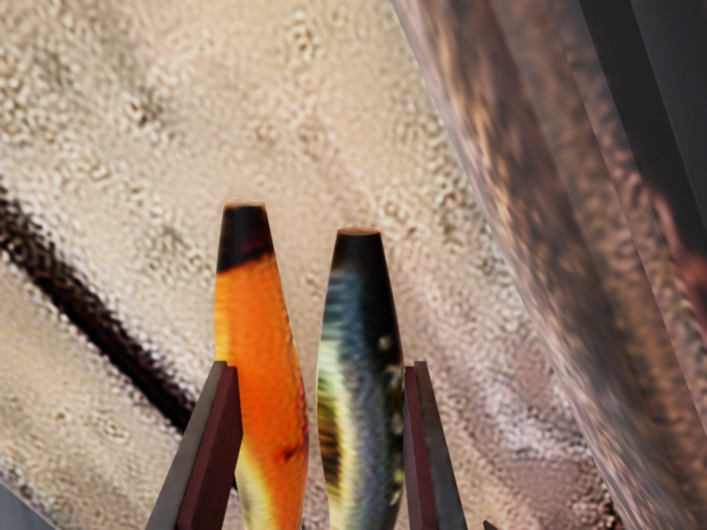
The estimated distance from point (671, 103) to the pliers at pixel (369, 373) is nine centimetres.
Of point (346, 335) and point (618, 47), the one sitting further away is point (346, 335).
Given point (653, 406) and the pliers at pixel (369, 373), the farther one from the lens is the pliers at pixel (369, 373).
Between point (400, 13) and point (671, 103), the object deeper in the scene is point (400, 13).
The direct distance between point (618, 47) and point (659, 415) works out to eight centimetres.
